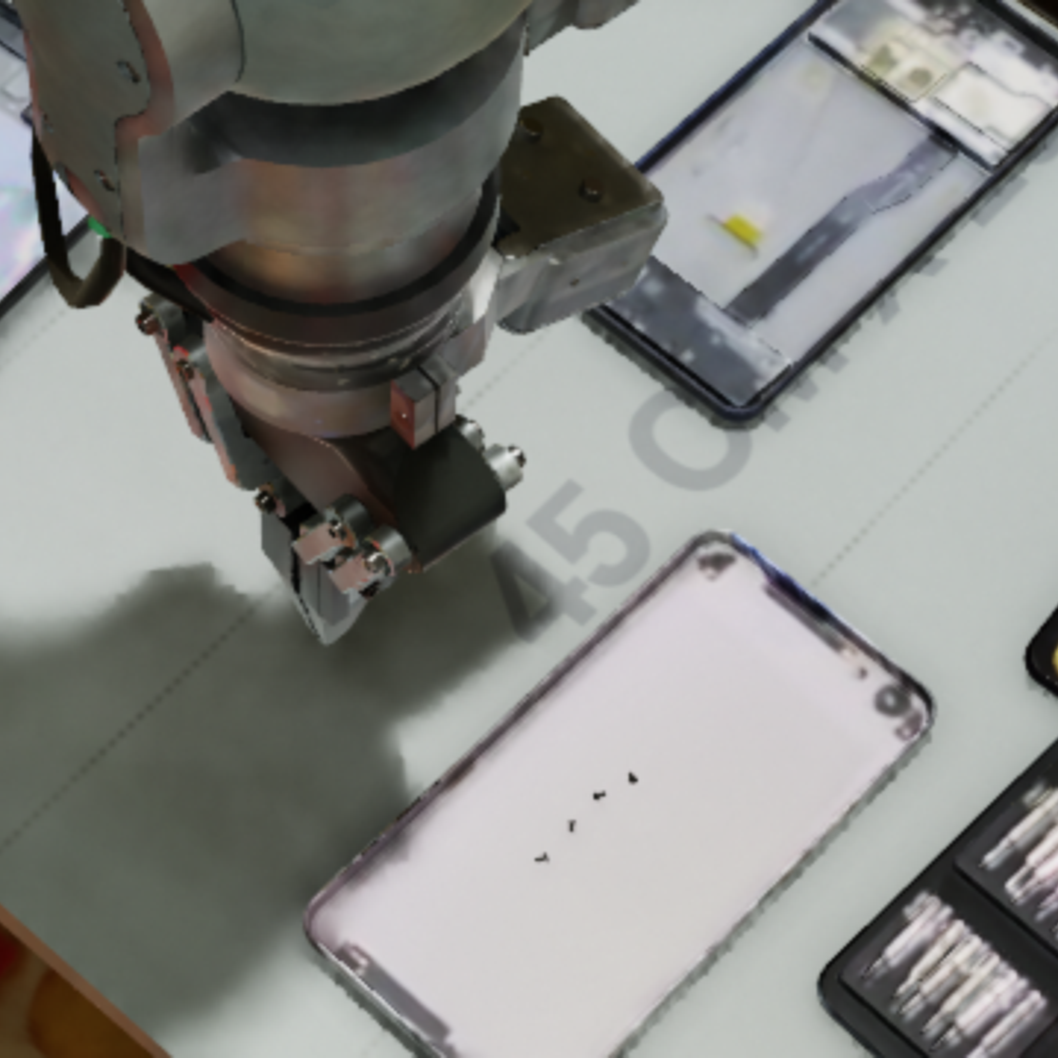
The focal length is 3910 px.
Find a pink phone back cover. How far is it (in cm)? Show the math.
Pixel: (745, 662)
Edges: (405, 1034), (831, 608)
Span in pixels = sqrt((831 - 405)^2 + (1034 - 608)^2) = 602 px
Real span ≈ 15.4 cm
Distance from the camera = focal length * real span / span in pixels = 3910 * 15.4 / 602 = 100.0 cm
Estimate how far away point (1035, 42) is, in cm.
105.0
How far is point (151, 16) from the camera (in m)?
0.640
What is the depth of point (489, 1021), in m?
0.920
